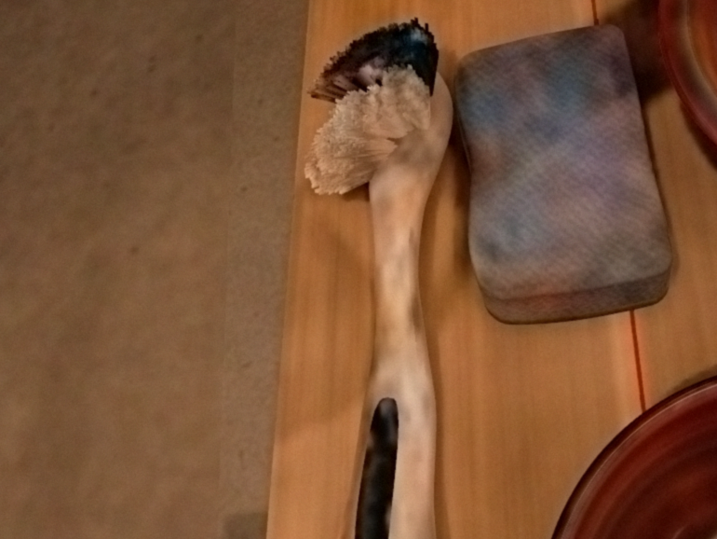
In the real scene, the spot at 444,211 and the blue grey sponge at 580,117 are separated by 67 millimeters, point to point.
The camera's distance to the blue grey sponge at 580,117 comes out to 278 millimeters.
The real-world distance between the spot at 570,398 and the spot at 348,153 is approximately 130 millimeters.
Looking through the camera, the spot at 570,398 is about 264 millimeters away.
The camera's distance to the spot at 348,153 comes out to 302 millimeters.
